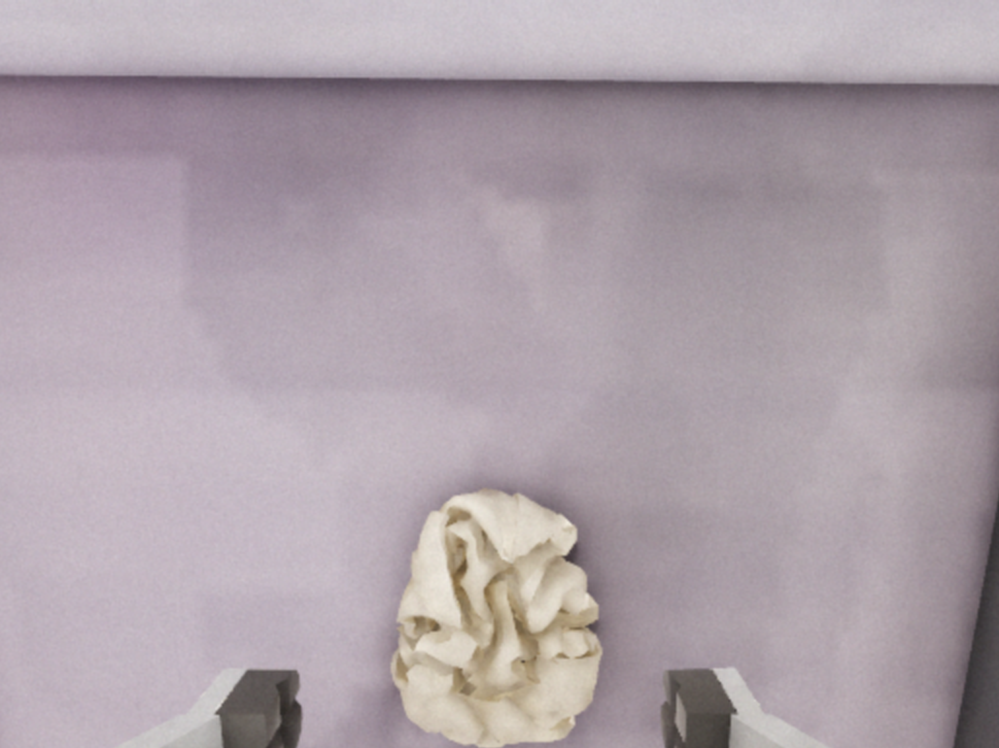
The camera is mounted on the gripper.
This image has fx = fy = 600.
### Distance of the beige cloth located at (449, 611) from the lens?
around 179 millimetres

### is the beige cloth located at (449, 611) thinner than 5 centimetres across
nope

